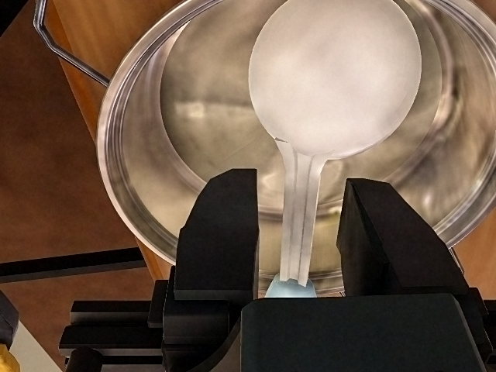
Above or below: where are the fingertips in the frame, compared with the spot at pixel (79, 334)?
Above

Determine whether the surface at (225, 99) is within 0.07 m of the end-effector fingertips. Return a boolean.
True

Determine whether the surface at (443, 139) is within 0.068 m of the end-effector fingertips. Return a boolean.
True

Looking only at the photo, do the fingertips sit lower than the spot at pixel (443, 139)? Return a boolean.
True

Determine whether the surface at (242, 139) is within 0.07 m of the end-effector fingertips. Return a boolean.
True

